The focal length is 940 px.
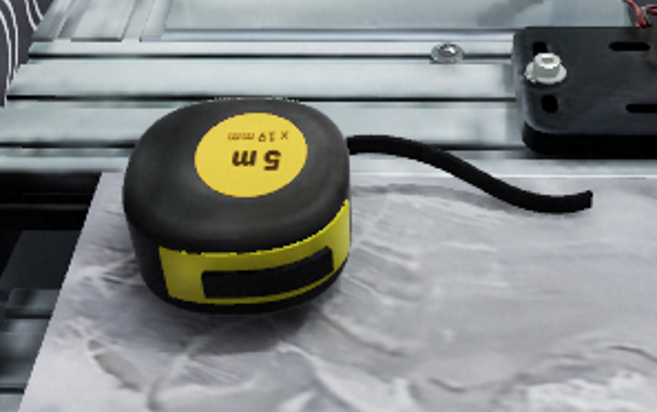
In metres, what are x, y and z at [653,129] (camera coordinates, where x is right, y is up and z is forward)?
(0.115, 0.027, 0.329)

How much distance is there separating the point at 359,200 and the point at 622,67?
11.8cm

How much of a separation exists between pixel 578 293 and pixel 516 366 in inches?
1.40

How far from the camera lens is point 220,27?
1.325 feet

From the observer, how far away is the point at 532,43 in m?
0.37

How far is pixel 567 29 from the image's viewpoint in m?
0.38

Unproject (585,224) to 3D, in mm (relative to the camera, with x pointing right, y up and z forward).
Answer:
(85, -6, 312)

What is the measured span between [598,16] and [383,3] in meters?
0.09

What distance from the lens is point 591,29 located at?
37.6 cm

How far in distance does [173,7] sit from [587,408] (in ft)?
0.84

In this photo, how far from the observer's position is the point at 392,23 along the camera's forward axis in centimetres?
40.1

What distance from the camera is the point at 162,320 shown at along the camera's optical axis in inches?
11.36

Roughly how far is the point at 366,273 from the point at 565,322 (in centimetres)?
6.3

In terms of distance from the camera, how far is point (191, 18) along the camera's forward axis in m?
0.41

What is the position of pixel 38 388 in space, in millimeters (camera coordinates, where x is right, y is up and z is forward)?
(-83, -52, 272)

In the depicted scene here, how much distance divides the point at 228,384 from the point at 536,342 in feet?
0.30

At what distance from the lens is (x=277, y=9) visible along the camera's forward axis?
1.353 feet

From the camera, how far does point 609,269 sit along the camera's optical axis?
296 mm
